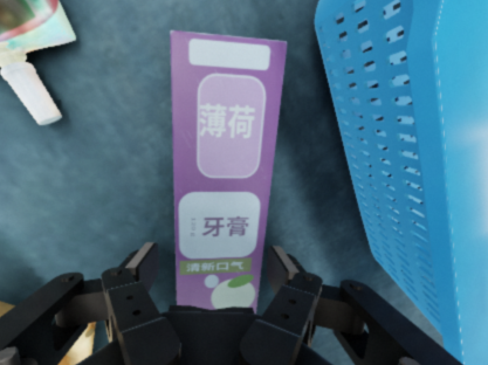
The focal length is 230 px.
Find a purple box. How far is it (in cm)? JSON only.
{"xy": [214, 269], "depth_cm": 14.4}
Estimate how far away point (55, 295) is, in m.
0.086
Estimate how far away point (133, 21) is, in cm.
12.6
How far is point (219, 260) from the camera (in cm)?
14.2
